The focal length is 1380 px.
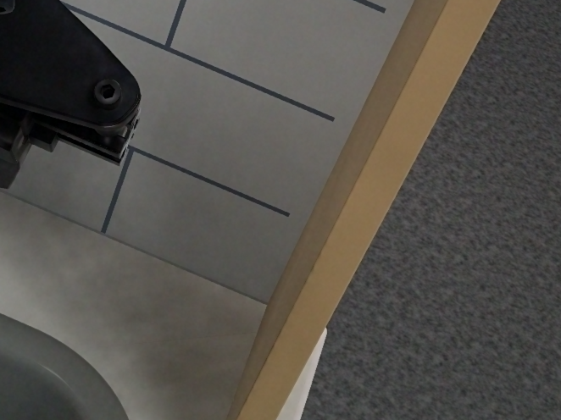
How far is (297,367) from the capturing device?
329 millimetres

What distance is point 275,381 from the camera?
333mm

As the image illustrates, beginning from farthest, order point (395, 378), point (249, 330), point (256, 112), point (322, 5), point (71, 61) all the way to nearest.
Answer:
1. point (395, 378)
2. point (249, 330)
3. point (256, 112)
4. point (322, 5)
5. point (71, 61)

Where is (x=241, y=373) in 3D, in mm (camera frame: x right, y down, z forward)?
(-11, 48, 399)

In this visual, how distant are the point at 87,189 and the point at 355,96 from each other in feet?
0.300

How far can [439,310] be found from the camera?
142.8 cm

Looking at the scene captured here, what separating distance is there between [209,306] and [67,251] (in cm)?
4.6

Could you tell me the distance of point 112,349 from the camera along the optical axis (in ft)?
1.278

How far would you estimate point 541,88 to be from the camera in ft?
5.912

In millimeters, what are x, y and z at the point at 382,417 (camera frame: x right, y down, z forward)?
(96, 195, 1294)

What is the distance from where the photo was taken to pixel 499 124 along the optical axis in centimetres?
171.1

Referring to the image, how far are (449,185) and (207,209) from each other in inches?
47.34

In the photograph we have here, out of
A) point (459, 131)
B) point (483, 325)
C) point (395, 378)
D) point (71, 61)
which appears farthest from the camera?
point (459, 131)

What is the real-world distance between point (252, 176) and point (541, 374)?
1.066 meters

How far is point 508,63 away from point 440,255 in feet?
1.396

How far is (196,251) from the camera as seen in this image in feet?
1.367

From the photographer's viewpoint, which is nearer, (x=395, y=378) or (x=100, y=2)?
(x=100, y=2)

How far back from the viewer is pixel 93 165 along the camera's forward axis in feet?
1.329

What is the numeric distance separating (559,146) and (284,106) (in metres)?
1.387

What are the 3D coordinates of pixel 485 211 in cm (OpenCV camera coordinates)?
(23.2, 0.1, 157.5)

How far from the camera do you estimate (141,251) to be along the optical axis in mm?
421

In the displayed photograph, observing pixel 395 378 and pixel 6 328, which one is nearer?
pixel 6 328

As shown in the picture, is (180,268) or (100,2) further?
(180,268)
